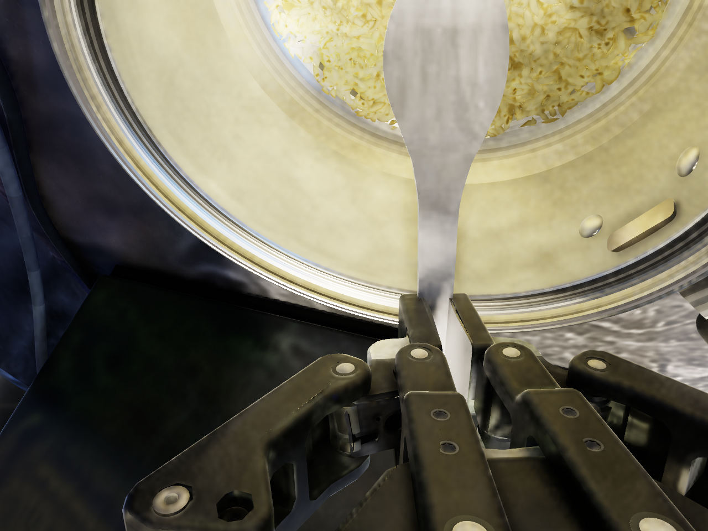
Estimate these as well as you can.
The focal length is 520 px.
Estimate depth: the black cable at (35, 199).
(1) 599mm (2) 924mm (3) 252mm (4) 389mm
4

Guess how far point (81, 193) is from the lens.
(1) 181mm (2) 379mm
2

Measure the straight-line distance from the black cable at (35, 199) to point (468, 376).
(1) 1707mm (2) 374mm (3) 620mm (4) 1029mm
2

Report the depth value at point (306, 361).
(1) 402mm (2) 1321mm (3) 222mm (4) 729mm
1

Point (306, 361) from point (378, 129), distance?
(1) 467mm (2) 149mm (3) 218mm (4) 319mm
3

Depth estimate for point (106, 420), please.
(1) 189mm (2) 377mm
2

